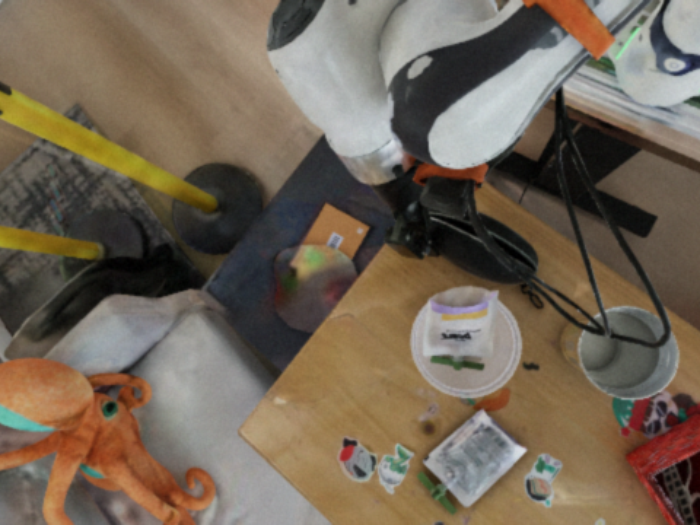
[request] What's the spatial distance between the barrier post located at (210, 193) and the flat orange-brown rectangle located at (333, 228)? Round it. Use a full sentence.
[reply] From the barrier post located at (210, 193) to the flat orange-brown rectangle located at (333, 228) it is 0.7 m.
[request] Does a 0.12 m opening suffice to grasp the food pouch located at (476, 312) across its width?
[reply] Yep.
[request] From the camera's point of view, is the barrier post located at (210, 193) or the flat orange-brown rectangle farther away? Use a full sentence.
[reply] Comparing the flat orange-brown rectangle with the barrier post located at (210, 193), the object at greater depth is the barrier post.
